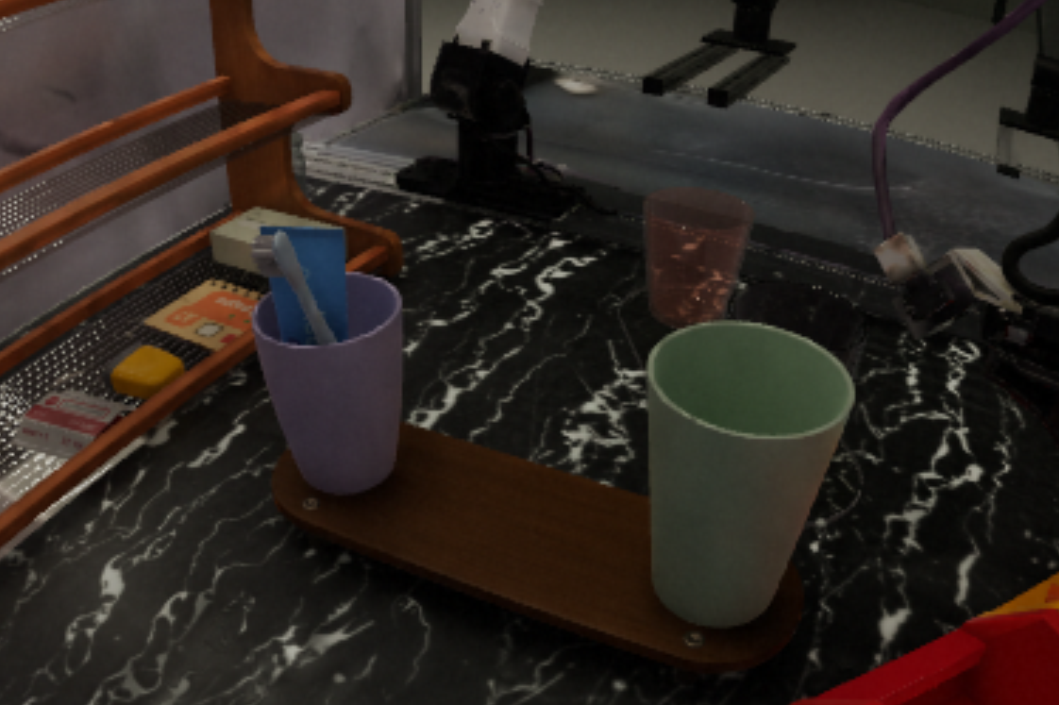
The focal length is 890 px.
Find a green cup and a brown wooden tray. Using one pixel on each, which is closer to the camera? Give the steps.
Green cup: at (731, 496), depth ~ 35.4 cm
Brown wooden tray: at (454, 494), depth ~ 48.3 cm
Compare the depths: 35.4 < 48.3
Closer to the camera: green cup
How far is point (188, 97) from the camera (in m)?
0.652
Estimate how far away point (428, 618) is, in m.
0.447
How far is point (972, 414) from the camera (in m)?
0.632
